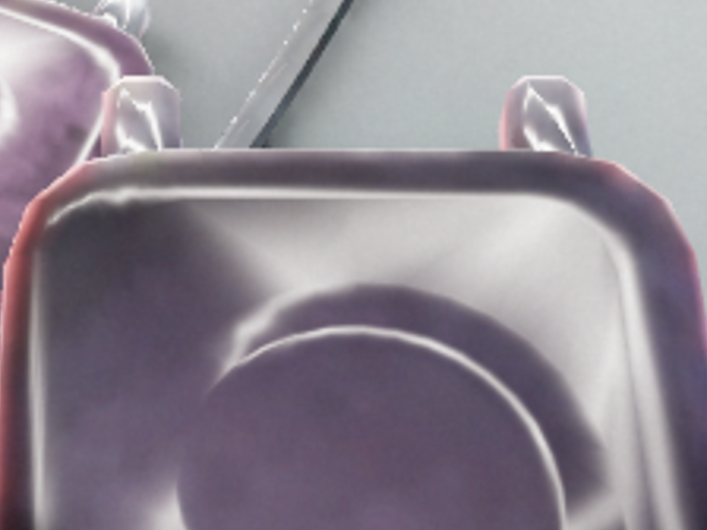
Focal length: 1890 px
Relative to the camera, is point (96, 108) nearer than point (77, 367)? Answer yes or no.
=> no
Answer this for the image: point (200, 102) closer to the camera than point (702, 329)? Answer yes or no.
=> no
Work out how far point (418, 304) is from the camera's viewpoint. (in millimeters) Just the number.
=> 89
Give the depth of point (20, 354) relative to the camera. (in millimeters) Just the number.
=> 88
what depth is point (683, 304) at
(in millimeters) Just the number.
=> 91
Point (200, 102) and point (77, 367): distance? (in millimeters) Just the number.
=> 91
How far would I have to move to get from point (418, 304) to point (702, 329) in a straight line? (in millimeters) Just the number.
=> 14
